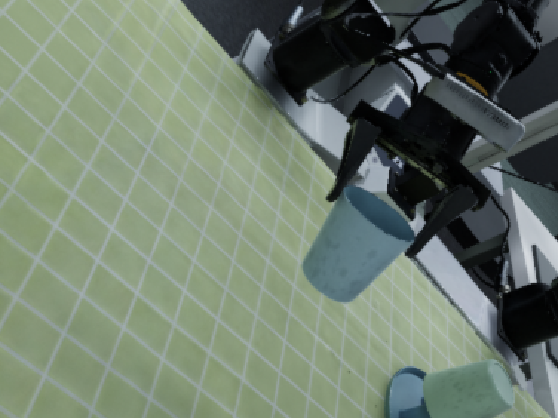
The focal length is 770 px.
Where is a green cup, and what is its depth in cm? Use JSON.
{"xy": [477, 389], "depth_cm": 85.2}
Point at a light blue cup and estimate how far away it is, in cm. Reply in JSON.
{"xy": [362, 237], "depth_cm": 63.3}
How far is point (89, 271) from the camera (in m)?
0.642
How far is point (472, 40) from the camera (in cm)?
71.3
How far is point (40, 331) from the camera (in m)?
0.577
